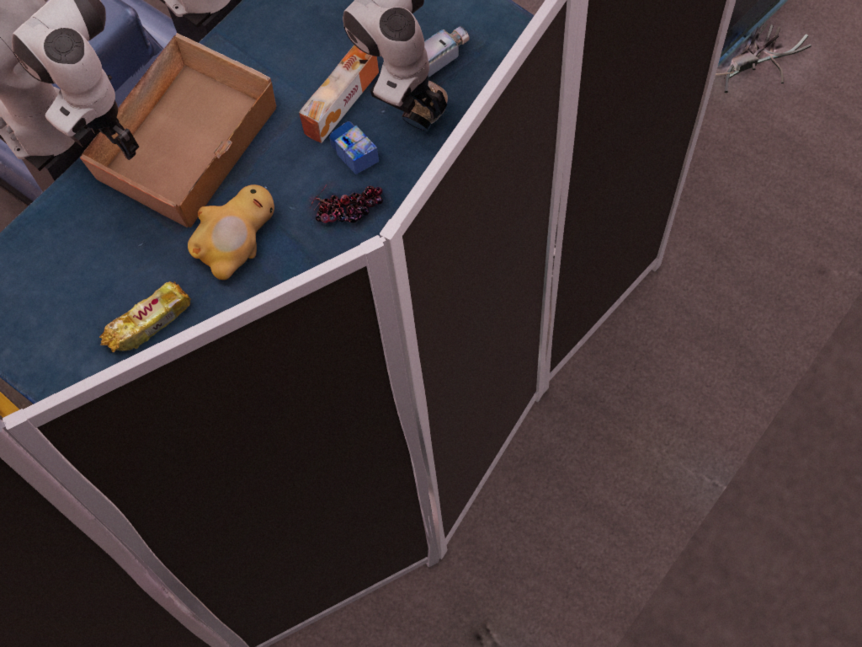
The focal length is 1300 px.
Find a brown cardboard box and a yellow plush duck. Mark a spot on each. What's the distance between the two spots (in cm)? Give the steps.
Brown cardboard box: at (203, 87), depth ≈ 296.3 cm
Yellow plush duck: at (239, 223), depth ≈ 271.2 cm
Gap in the image plane ≈ 35.2 cm
Depth gap = 296.3 - 271.2 = 25.1 cm
Straight-line distance = √(gap in the image plane² + depth gap²) = √(35.2² + 25.1²) = 43.2 cm
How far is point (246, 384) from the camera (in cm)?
181.6
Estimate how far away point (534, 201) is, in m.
2.282
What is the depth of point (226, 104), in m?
2.941
